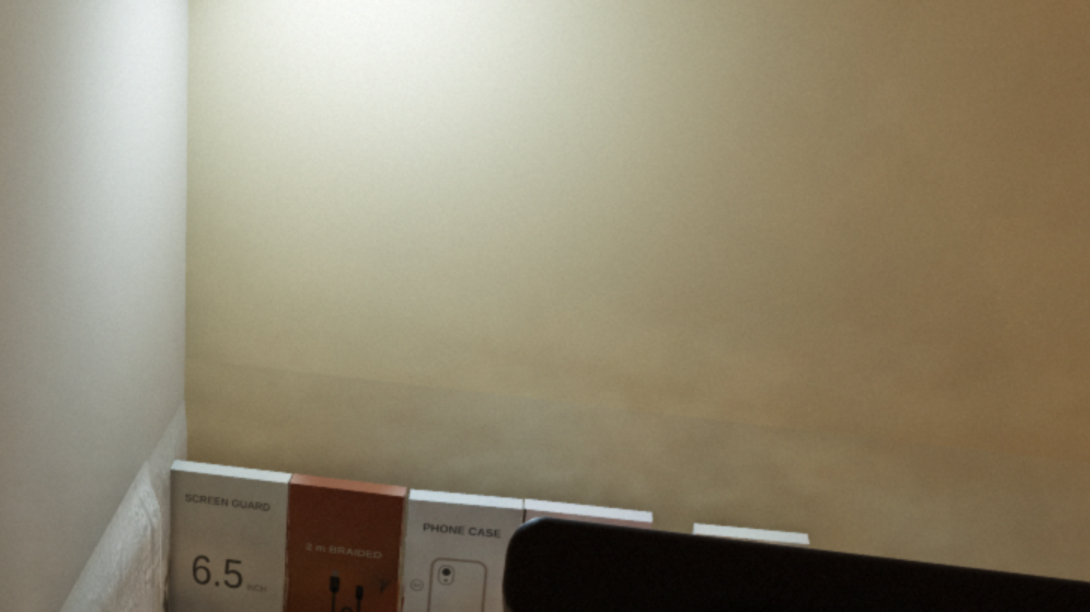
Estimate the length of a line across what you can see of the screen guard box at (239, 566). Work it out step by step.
Physical size: about 9.9 cm
Edges: (169, 563), (286, 569)
Apparent size = sqrt((286 - 169)^2 + (569 - 563)^2) = 117 px
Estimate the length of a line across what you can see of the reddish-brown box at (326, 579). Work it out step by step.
Physical size: about 9.4 cm
Edges: (286, 577), (399, 584)
Apparent size = sqrt((399 - 286)^2 + (584 - 577)^2) = 113 px
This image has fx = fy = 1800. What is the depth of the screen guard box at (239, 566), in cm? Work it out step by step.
Depth = focal length * physical size / apparent size = 1800 * 9.9 / 117 = 152.3 cm
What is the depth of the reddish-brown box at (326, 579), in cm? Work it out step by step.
Depth = focal length * physical size / apparent size = 1800 * 9.4 / 113 = 149.7 cm
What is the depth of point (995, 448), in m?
1.417
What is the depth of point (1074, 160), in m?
1.315
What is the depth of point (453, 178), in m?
1.382
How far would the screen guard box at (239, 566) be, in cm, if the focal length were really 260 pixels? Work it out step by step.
Depth = focal length * physical size / apparent size = 260 * 9.9 / 117 = 22.0 cm
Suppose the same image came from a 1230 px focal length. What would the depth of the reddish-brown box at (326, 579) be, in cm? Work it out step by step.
Depth = focal length * physical size / apparent size = 1230 * 9.4 / 113 = 102.3 cm
